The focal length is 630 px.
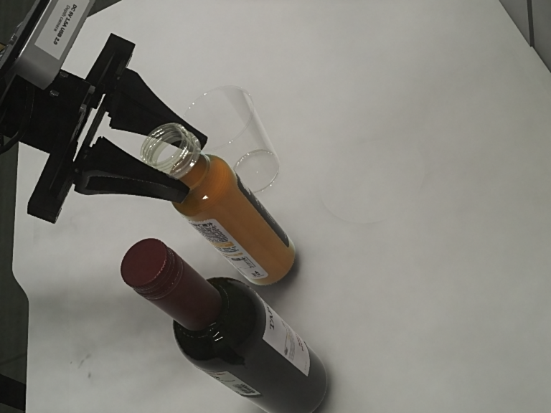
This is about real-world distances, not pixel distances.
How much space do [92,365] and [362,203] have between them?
301mm

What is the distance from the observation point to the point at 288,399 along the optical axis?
463mm

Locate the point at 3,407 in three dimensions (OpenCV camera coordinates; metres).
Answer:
(-0.675, 0.500, 1.573)

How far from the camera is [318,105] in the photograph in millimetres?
670

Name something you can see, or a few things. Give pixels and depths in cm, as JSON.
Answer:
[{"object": "orange juice bottle", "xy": [211, 184], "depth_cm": 45.8}, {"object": "dark wine bottle", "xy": [201, 312], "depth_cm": 36.8}]

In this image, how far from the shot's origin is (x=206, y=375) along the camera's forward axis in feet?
1.829

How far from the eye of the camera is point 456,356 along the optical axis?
0.486 m

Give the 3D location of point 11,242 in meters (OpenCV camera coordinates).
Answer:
(-0.782, 0.107, 1.873)

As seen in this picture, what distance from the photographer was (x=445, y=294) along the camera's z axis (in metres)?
0.514

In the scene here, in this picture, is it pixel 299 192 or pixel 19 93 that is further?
pixel 299 192

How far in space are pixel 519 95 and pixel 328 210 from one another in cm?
20.6

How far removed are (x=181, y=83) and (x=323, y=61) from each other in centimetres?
18.2

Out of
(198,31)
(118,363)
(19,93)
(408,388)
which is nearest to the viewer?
(19,93)

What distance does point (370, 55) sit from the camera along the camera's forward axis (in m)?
0.679

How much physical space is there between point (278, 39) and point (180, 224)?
0.255 metres

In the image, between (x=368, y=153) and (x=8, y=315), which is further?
(x=8, y=315)

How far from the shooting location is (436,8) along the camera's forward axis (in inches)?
26.69

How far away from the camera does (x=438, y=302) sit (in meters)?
0.513
